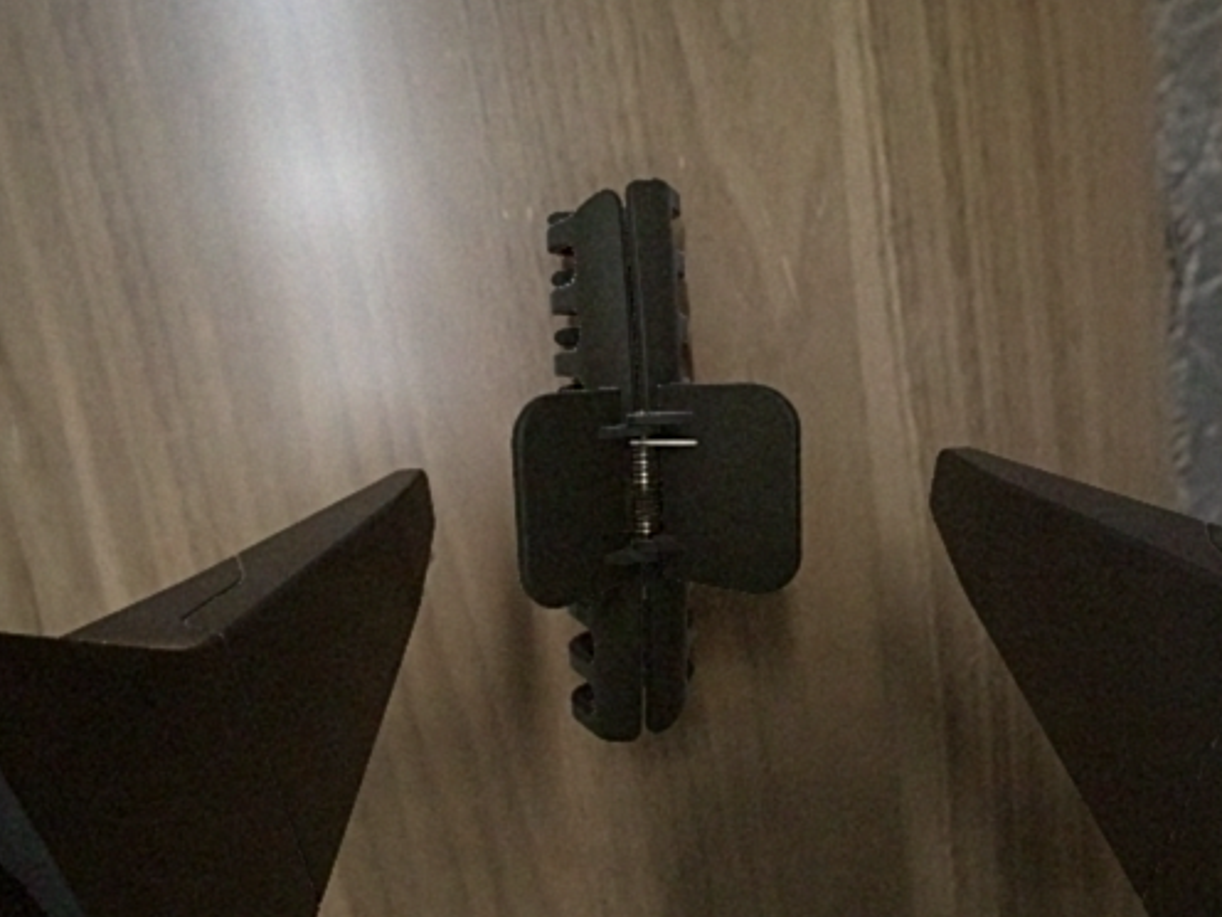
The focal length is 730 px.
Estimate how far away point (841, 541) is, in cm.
17.1
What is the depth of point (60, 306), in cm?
15.0
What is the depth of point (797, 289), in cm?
16.2
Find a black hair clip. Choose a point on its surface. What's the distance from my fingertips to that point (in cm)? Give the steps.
Where the fingertips would meet: at (678, 492), depth ≈ 11.2 cm
Black hair clip: at (700, 506), depth ≈ 12.1 cm
Forward = object depth - fingertip depth = 12.1 - 11.2 = 0.9 cm
Right of the fingertips ≈ 0.5 cm
Down from the fingertips ≈ 0.3 cm
Straight-line distance = √(forward² + right² + down²) = √(0.9² + 0.5² + 0.3²) = 1.1 cm
